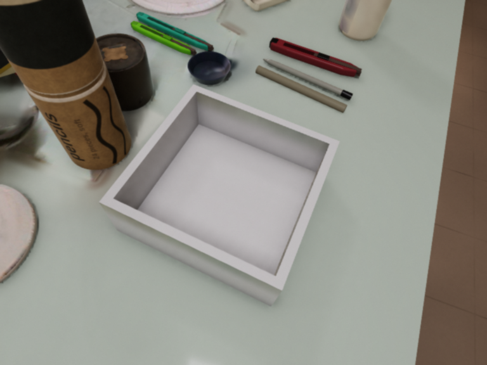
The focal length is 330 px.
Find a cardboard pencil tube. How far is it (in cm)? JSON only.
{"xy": [96, 133], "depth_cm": 31.1}
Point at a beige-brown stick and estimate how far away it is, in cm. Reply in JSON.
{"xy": [314, 97], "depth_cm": 42.8}
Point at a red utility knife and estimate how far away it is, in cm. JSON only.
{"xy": [275, 44], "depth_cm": 47.2}
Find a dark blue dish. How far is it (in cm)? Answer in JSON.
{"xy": [205, 63], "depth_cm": 45.4}
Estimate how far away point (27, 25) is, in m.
0.214
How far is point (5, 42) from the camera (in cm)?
22.6
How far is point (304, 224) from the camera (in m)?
0.274
